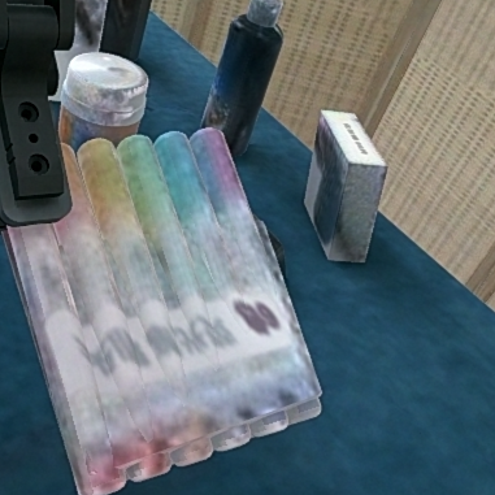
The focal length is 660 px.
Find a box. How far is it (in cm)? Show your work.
Position in the image: (344, 234)
Edge pixels: (332, 259), (357, 119)
Apparent size = √((357 - 332)² + (259 - 119)²) = 142 px
True size ≈ 12.1 cm
Distance from the camera = focal length · true size / apparent size = 660 · 12.1 / 142 = 56.2 cm
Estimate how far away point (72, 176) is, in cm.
21.5
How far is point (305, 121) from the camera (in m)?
1.641
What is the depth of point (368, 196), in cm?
52.5
